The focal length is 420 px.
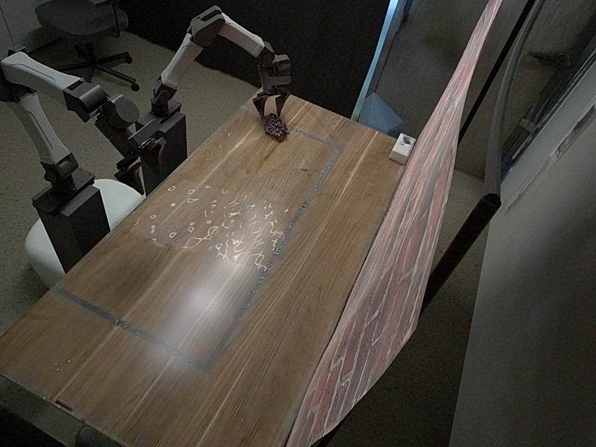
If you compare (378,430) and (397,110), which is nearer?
(378,430)

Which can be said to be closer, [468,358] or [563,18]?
[468,358]

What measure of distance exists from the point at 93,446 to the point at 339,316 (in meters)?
1.163

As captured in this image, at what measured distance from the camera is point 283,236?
1399 mm

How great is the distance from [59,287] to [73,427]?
2.896 feet

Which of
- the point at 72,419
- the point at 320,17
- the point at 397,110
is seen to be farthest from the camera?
the point at 397,110

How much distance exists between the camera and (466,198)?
117.61 inches

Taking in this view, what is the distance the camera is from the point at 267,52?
1575 mm

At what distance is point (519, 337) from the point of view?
1.720m

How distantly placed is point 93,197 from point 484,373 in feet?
5.747

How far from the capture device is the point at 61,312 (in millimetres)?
1109

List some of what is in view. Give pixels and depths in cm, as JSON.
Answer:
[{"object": "white power strip box", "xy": [404, 141], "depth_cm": 177.3}]

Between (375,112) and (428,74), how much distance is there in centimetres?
41.6

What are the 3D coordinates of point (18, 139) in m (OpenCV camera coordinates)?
(-1.724, -0.515, 2.610)

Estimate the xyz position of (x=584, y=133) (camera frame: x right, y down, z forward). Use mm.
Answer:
(1365, -428, 2016)

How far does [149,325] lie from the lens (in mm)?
1128

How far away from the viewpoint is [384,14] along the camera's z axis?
2609 millimetres

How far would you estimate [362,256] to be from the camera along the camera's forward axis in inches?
55.11
